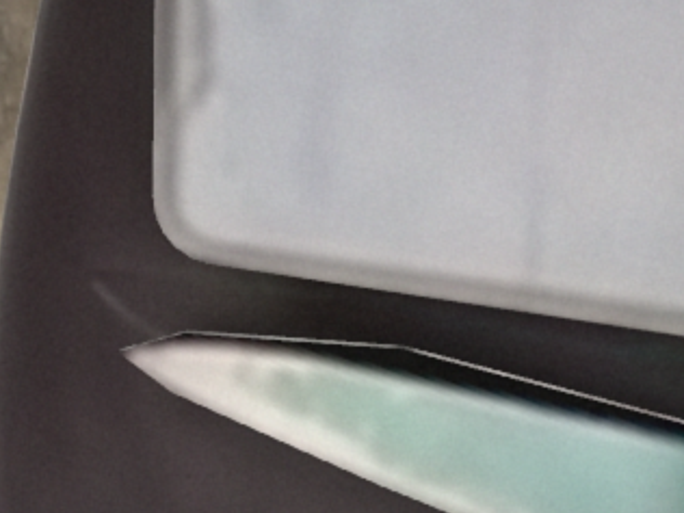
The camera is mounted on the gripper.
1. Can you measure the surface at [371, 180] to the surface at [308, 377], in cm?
roughly 2.9 cm
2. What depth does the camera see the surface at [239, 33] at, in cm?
Somewhere near 12.1 cm.
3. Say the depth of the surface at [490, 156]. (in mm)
Somewhere near 118 mm.
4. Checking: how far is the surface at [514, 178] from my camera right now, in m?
It's 0.118 m away.
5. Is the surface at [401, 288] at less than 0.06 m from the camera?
No.
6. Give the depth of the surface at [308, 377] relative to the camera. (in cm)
Estimated at 13.4 cm.
